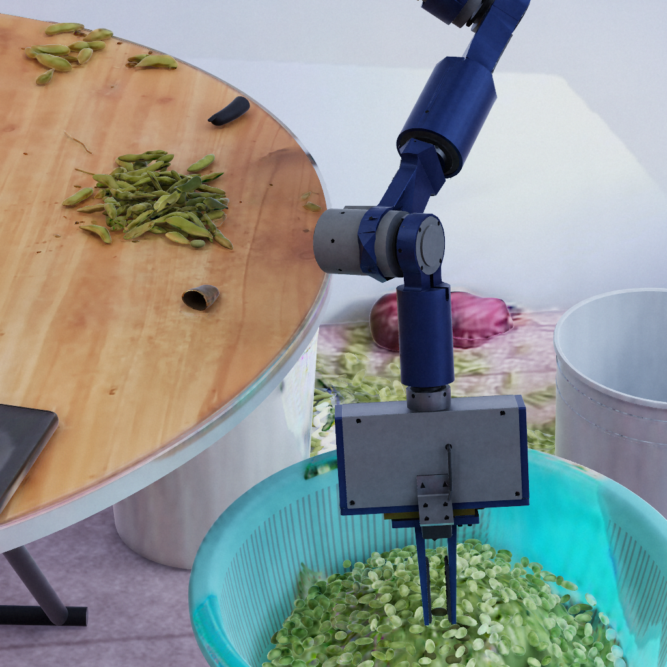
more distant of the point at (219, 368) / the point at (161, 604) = point at (161, 604)
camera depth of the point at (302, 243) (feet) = 6
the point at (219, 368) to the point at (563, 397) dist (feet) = 3
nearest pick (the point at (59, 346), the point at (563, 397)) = point at (59, 346)
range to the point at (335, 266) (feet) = 5
